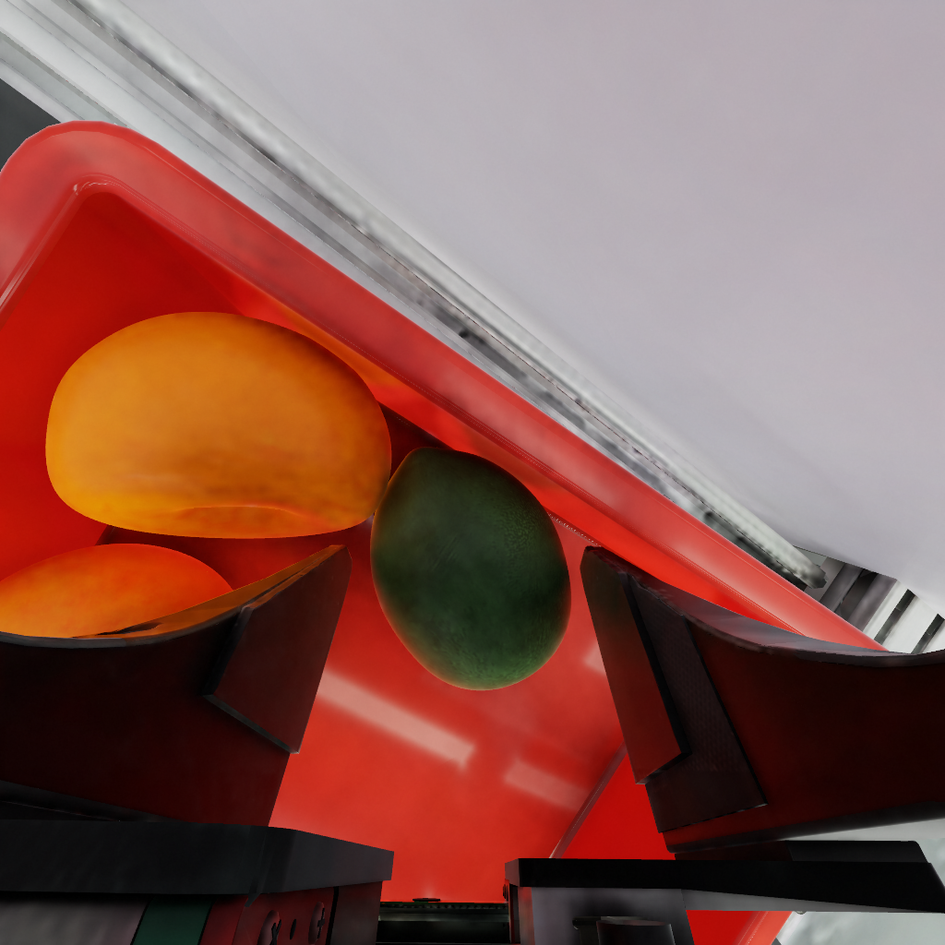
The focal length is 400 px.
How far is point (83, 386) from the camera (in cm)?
8.4
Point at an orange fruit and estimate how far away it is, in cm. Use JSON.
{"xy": [152, 450], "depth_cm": 8.1}
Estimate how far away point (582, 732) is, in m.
0.202
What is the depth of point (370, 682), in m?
0.179
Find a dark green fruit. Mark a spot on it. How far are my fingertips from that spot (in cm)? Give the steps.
Where the fingertips would meet: at (467, 544), depth ≈ 14.0 cm
Dark green fruit: at (485, 546), depth ≈ 11.4 cm
Forward = object depth - fingertip depth = 11.4 - 14.0 = -2.6 cm
Right of the fingertips ≈ 0.6 cm
Down from the fingertips ≈ -0.4 cm
Straight-line distance = √(forward² + right² + down²) = √((-2.6)² + 0.6² + (-0.4)²) = 2.7 cm
